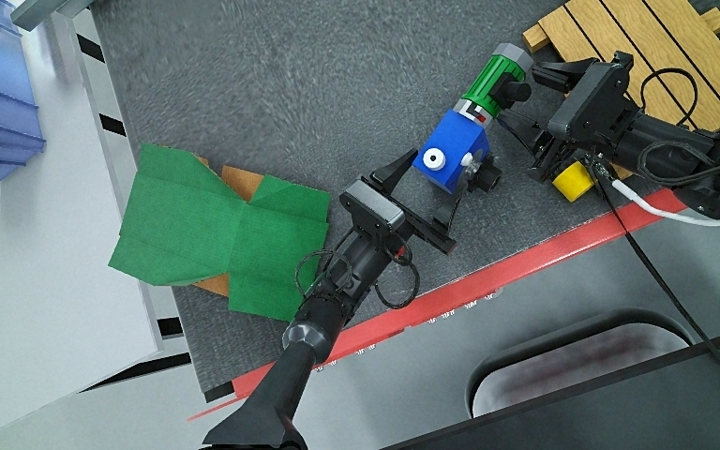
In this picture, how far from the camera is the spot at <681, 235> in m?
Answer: The camera is 1.224 m from the spot at <681, 235>.
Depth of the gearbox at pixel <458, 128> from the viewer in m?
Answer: It's 0.580 m away.
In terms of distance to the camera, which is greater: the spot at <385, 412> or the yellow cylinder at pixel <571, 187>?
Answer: Farther: the spot at <385, 412>
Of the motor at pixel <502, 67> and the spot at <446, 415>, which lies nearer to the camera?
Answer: Looks like the motor at pixel <502, 67>.
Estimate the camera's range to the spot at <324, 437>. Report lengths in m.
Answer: Depth: 1.529 m.
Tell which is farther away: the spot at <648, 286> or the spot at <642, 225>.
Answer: It's the spot at <648, 286>.
